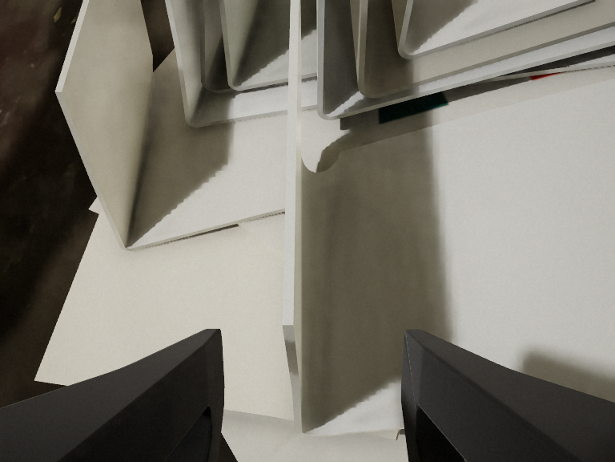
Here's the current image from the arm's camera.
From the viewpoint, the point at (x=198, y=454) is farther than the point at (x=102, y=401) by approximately 1.4 inches.
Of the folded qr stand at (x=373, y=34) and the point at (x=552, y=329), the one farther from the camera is the folded qr stand at (x=373, y=34).
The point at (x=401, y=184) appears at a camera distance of 8.5 inches.
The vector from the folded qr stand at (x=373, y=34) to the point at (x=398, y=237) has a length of 3.2 inches.
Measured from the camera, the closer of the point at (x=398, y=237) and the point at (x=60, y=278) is the point at (x=398, y=237).
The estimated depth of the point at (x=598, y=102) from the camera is 7.8 inches.
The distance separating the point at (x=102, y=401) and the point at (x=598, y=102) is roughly 7.3 inches.
